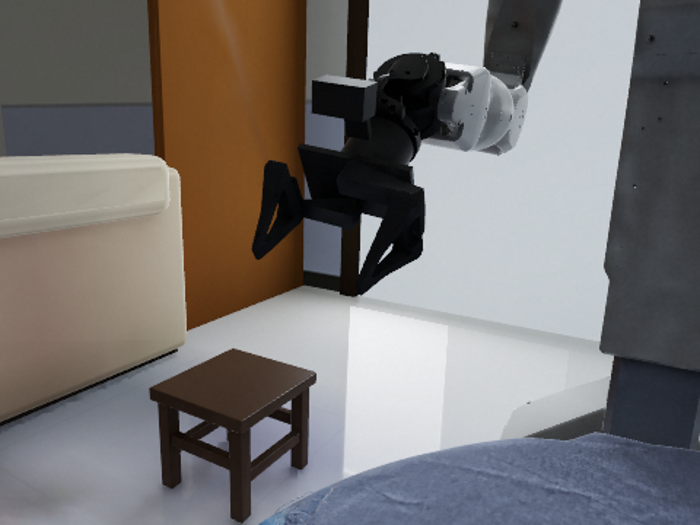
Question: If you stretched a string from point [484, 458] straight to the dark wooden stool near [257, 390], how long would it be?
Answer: 88.0 cm.

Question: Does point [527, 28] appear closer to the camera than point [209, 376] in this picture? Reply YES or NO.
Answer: YES.

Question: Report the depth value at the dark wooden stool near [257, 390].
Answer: 141.3 cm.

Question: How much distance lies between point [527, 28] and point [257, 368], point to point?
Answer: 109.5 cm.

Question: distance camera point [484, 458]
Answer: 63.5 cm.

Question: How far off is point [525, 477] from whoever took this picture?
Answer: 60.3 cm.

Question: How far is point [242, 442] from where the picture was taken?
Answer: 129.7 cm.

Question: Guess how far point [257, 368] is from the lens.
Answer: 154.4 cm.

